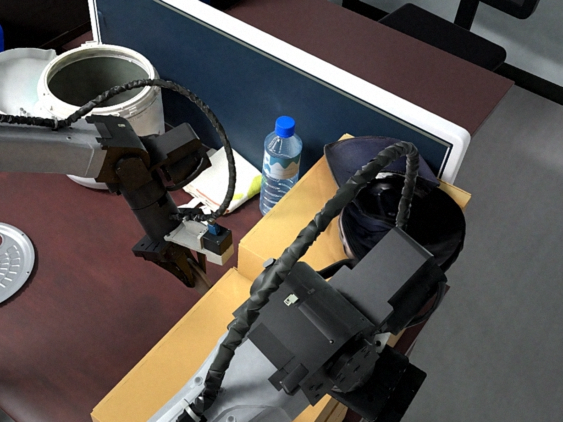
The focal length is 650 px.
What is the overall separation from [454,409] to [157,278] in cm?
105.3

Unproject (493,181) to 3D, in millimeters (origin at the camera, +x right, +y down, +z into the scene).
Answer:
(779, -108, 2383)

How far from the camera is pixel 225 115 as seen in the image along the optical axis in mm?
1219

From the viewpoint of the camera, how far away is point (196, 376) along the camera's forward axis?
407 millimetres

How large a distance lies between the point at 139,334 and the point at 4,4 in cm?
98.1

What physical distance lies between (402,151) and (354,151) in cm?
53.7

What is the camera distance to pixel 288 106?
1.105 m

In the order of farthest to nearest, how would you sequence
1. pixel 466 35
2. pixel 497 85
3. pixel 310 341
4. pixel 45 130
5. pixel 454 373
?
pixel 466 35
pixel 454 373
pixel 497 85
pixel 45 130
pixel 310 341

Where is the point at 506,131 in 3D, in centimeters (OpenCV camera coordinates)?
(89.6, -31.6, 258.2)

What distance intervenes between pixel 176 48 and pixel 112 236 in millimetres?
363

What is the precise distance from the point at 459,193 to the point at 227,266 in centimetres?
41.6

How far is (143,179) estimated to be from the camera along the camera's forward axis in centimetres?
83.6

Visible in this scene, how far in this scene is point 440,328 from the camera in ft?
6.365

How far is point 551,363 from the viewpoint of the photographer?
1.888m

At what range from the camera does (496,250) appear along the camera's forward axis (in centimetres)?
216.2

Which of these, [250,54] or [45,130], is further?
[250,54]

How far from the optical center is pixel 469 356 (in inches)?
74.10

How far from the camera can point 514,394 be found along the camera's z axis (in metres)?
1.812

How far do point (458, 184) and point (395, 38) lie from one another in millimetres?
880

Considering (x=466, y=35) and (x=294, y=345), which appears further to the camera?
(x=466, y=35)

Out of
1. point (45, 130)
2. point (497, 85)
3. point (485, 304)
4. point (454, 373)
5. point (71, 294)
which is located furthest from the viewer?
point (485, 304)

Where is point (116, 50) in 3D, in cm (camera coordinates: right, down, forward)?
(-30.2, -29.4, 118.8)

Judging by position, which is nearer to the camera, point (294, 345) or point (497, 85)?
point (294, 345)
